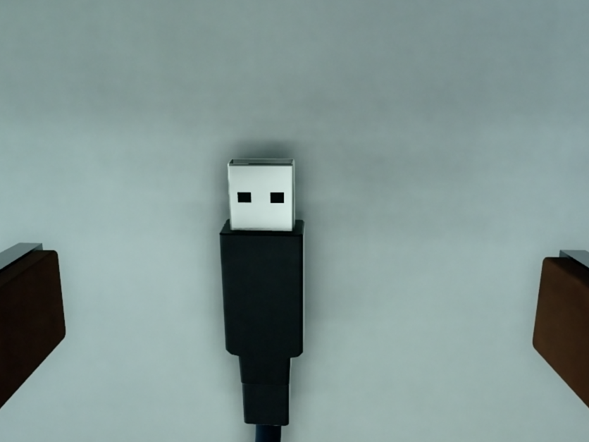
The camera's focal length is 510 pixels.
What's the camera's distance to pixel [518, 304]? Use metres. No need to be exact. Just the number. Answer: 0.11
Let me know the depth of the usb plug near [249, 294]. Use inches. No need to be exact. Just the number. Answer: 4
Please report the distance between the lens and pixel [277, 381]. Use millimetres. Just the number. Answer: 104
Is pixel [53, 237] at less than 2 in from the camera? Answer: No.
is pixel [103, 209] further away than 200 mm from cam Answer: No.
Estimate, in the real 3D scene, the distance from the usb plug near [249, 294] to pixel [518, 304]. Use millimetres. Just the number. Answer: 57
